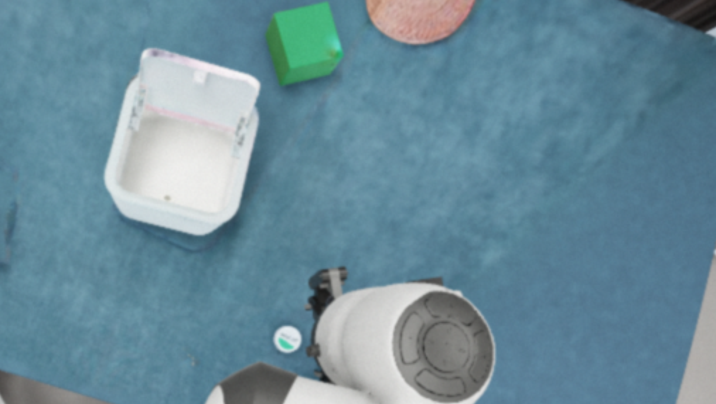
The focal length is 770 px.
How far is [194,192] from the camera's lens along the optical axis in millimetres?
951

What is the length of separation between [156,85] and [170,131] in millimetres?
179

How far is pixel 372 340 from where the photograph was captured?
0.50 metres

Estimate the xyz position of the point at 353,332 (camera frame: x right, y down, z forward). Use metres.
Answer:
(-0.005, 0.091, 0.535)

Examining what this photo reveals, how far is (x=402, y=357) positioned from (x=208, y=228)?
1.409ft

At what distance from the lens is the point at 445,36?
3.520ft

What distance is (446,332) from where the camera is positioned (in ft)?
1.61

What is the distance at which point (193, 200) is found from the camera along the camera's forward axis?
94.9 cm

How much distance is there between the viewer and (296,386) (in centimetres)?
50.8

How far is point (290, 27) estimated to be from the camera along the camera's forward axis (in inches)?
37.31

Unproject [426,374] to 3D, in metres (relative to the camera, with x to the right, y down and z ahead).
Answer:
(0.041, 0.107, 0.476)

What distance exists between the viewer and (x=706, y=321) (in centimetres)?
197.0

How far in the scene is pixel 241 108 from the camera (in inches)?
31.45

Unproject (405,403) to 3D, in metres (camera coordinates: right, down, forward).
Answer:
(0.029, 0.126, 0.482)
